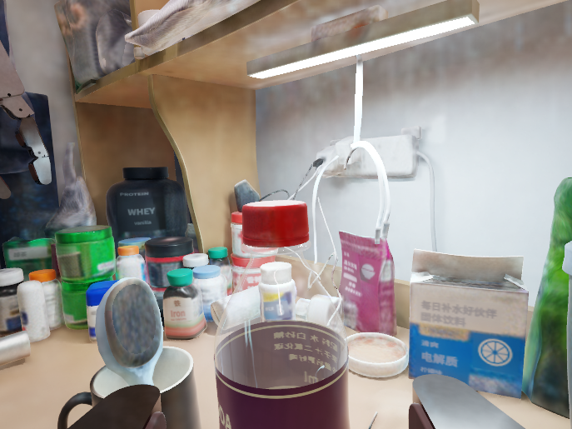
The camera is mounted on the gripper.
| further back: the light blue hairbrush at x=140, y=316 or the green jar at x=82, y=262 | The green jar. |
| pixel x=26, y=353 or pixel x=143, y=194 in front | Pixel x=26, y=353. |
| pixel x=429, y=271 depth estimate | 465 mm. |
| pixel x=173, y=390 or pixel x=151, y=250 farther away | Pixel x=151, y=250. |
